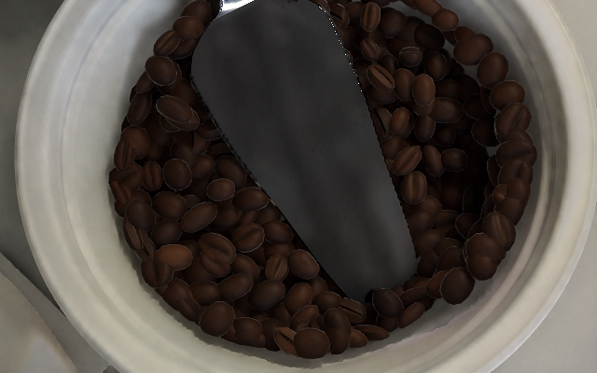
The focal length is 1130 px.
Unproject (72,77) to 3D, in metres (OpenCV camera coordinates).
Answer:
(-0.063, -0.030, 0.314)

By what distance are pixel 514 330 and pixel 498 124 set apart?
2.37 inches

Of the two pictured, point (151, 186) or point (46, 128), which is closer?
point (46, 128)

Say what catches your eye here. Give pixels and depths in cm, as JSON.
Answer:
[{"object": "metal utensil", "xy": [283, 88], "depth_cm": 32.8}]

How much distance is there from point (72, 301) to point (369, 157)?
9.6 cm

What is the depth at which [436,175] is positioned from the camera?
13.01 inches

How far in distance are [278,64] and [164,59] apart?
1.29 inches

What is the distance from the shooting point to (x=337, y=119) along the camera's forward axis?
329 millimetres

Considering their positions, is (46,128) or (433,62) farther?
(433,62)

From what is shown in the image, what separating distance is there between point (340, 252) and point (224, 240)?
0.111ft

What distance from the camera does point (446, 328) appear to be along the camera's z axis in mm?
306

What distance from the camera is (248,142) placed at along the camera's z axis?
0.326 metres

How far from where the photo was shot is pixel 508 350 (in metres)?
0.283

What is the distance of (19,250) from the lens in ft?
1.155

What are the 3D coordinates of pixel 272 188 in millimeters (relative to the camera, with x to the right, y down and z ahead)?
(-7, 1, 325)

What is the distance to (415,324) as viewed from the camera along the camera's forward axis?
327mm

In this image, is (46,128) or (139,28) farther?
(139,28)

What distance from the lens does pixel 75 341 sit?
0.340 m
